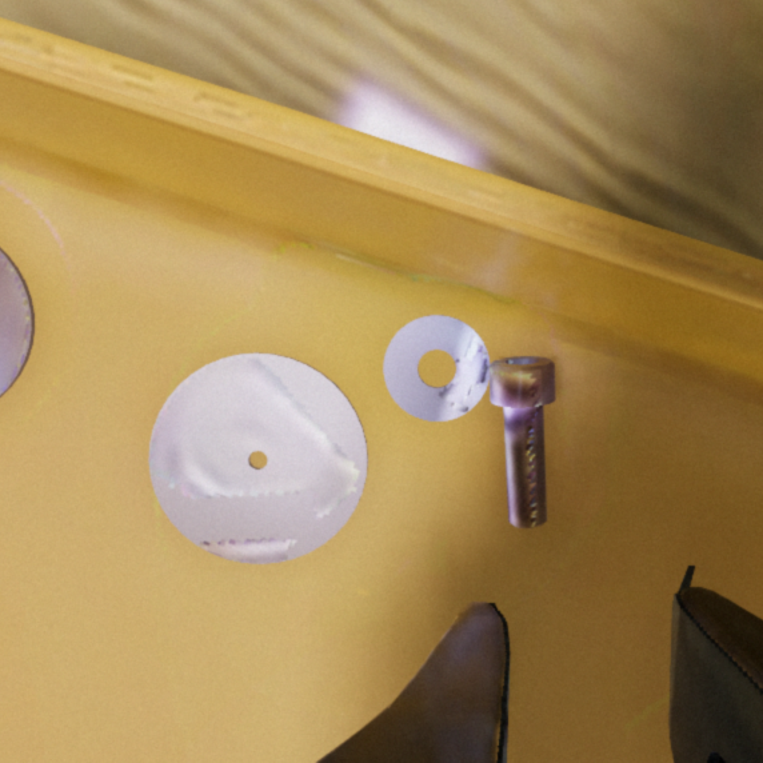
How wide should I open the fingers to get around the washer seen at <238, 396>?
0.033 meters
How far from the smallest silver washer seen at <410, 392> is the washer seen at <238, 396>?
0.027 meters
